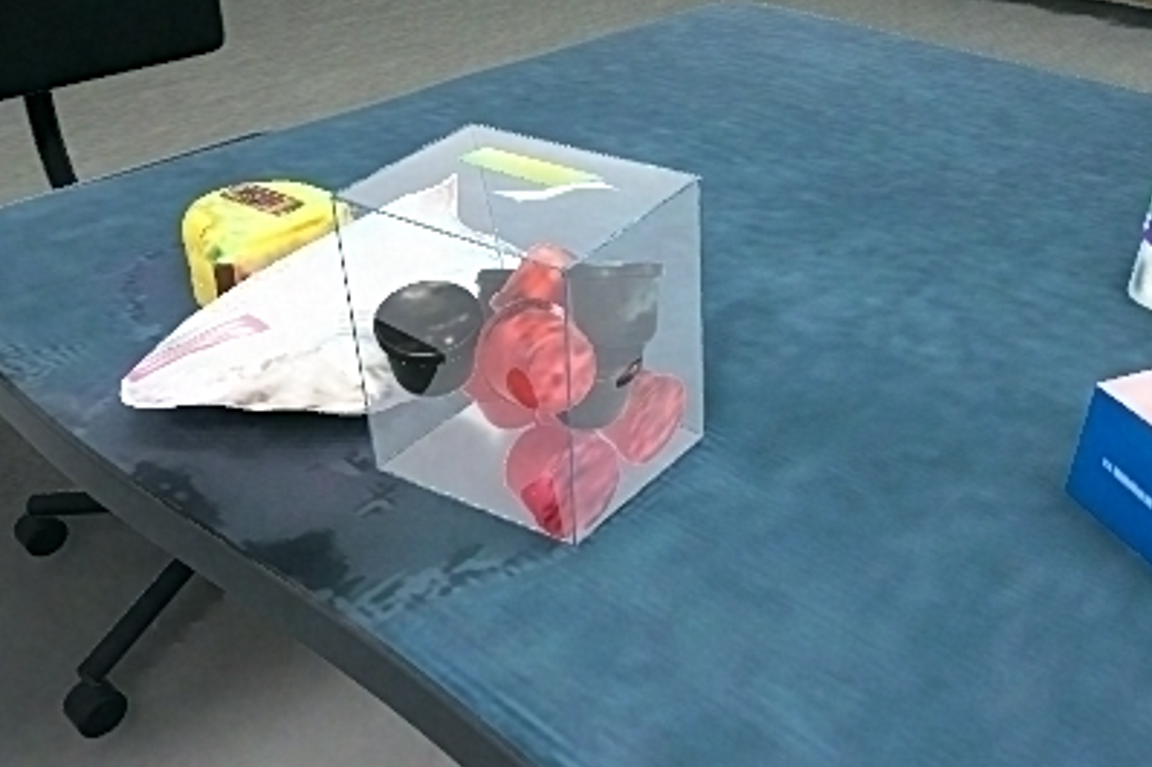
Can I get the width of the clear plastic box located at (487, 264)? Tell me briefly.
Probably around 118 mm.
